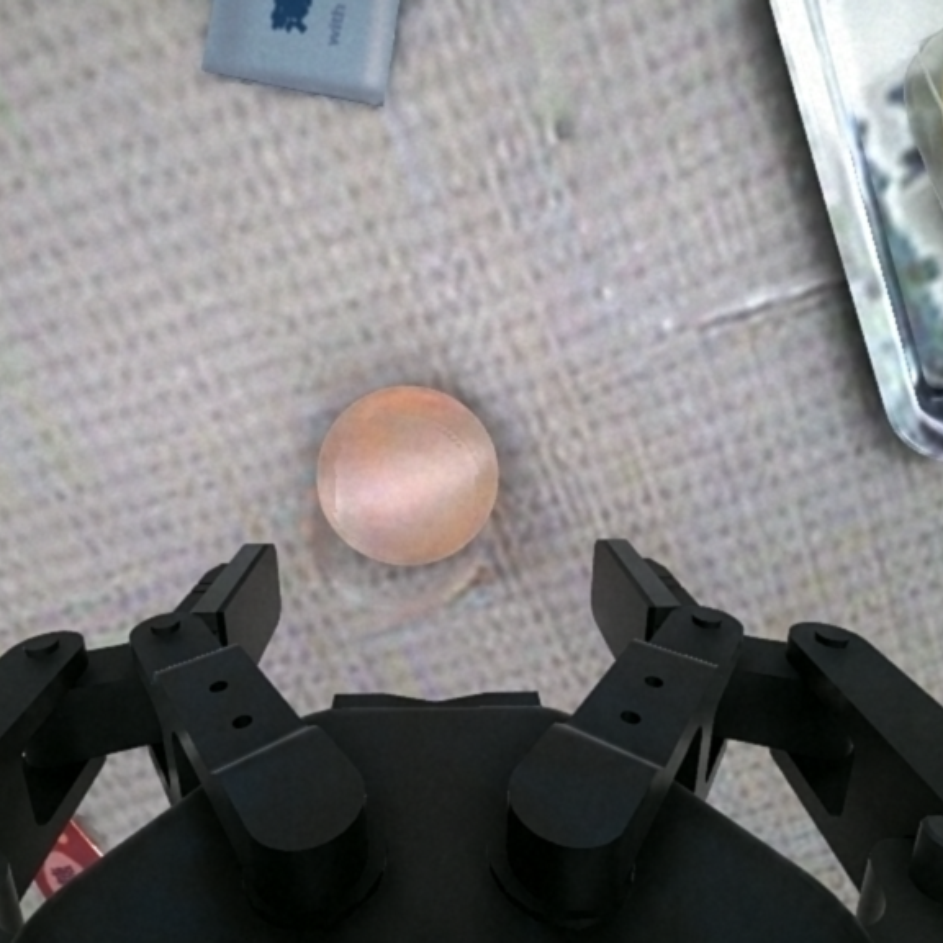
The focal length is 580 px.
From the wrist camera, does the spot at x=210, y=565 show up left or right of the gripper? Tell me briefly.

Left.

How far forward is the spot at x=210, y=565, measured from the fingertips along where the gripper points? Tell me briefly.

Around 7.4 centimeters to go.

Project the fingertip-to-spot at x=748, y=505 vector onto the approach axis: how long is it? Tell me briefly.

Something like 7.4 centimeters.

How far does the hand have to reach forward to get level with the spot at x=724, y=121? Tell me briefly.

7.5 centimeters from the fingertips.

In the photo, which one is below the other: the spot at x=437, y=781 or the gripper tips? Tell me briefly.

In the photo, the spot at x=437, y=781 is below the gripper tips.

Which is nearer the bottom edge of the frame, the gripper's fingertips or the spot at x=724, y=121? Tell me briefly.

The gripper's fingertips are nearer the bottom of the frame than the spot at x=724, y=121.

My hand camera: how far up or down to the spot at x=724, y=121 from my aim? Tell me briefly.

You need 12.5 centimeters up.

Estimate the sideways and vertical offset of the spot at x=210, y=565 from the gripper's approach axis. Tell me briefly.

Go 9.0 centimeters left and 3.4 centimeters down.

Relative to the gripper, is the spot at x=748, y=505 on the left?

no

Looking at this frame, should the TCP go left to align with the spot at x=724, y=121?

no

